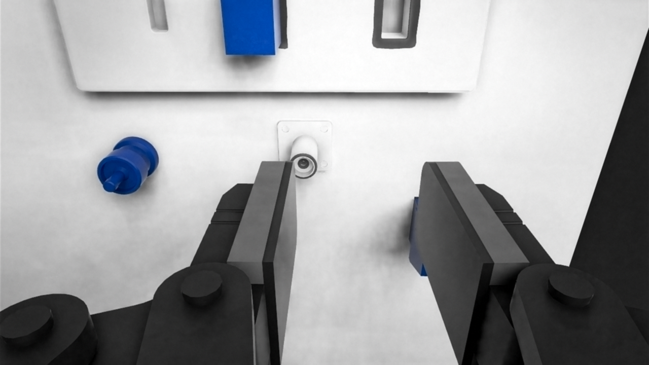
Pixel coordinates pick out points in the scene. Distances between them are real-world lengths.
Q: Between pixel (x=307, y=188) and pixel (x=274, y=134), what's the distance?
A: 2.3 cm
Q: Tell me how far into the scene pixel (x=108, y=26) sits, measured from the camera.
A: 11.8 cm
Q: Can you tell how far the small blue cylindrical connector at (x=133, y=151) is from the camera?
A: 13.5 cm
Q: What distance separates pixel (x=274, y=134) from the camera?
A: 14.3 cm
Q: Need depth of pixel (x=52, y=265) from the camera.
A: 16.8 cm
